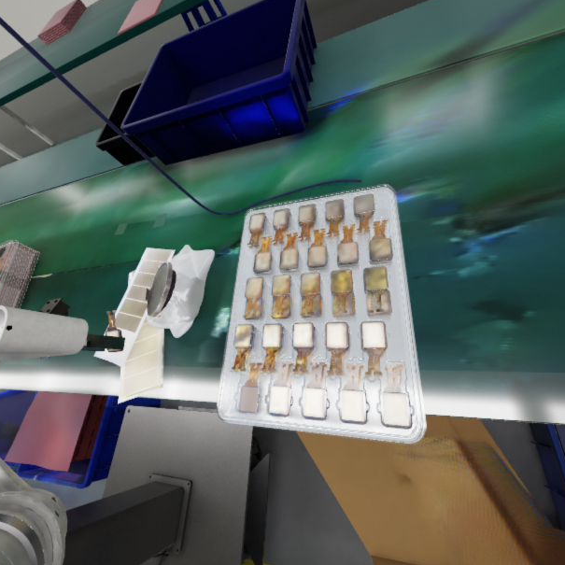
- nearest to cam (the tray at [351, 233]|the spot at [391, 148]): the tray at [351, 233]
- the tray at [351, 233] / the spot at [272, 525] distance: 1.15 m
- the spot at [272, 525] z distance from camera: 1.06 m
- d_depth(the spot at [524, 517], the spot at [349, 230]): 0.17 m
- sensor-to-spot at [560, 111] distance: 0.45 m
